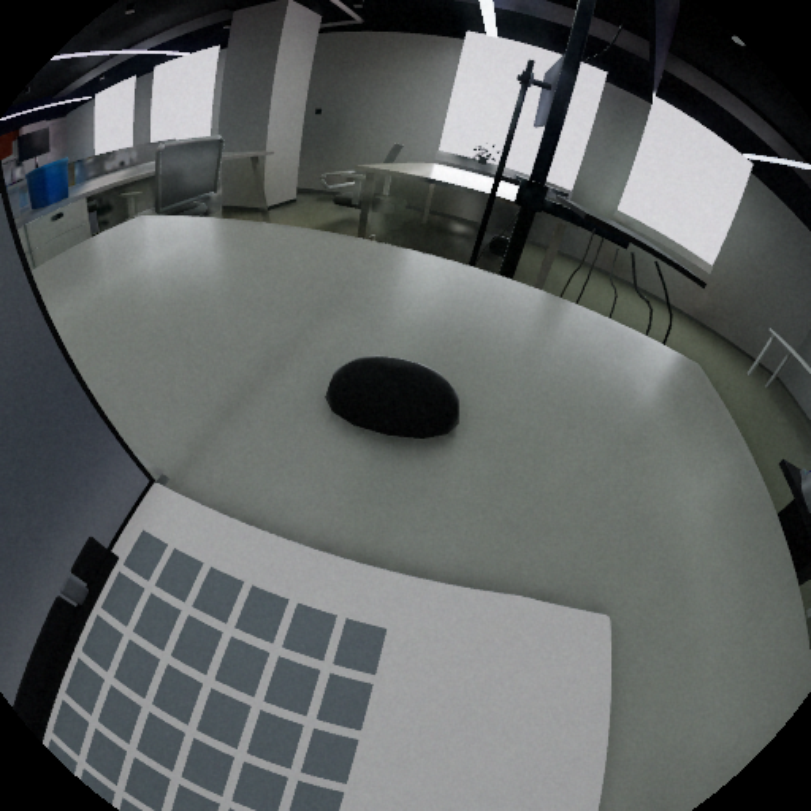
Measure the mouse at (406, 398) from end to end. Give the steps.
Real size ≈ 8.4 cm
Edges: (331, 380), (459, 412)
Size in pixels = √((459 - 331)² + (412 - 380)²) = 132 px
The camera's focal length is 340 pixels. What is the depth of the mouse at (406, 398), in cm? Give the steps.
Depth = focal length · real size / size in pixels = 340 · 8.4 / 132 = 21.6 cm
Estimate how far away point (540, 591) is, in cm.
15.2
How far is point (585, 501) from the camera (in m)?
0.201
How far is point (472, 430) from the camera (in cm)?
23.1
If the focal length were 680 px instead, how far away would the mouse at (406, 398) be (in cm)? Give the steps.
Depth = focal length · real size / size in pixels = 680 · 8.4 / 132 = 43.3 cm
